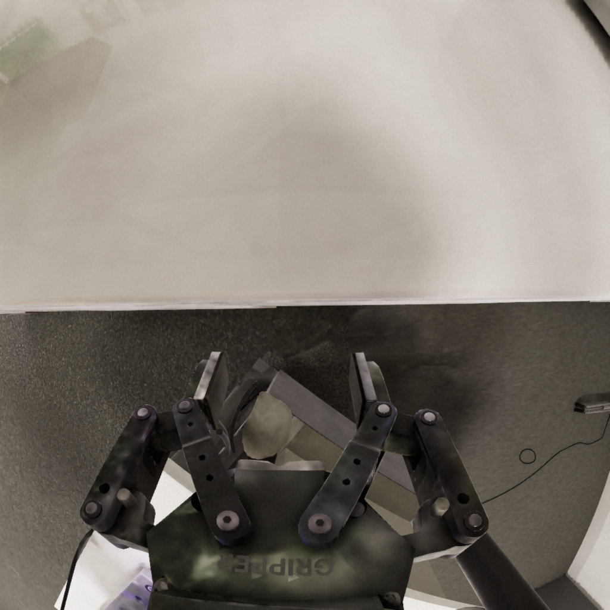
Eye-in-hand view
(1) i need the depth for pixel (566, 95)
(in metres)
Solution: 0.097 metres
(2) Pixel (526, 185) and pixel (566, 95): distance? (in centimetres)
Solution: 8.3 centimetres
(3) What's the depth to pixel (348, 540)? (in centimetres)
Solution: 7.3 centimetres
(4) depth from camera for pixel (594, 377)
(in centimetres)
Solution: 97.2 centimetres
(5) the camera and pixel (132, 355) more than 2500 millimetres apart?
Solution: nope
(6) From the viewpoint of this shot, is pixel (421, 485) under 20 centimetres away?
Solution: yep
